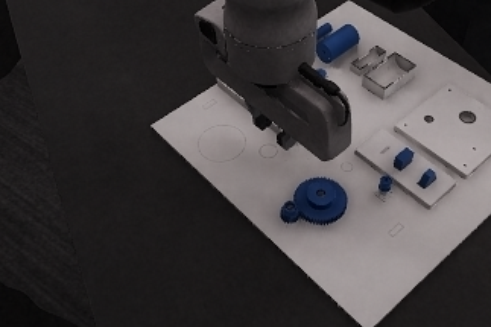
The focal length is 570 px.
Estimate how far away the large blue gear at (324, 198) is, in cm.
69.8
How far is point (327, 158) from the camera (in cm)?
56.4
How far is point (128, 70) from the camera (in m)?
0.834
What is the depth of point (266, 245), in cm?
64.5
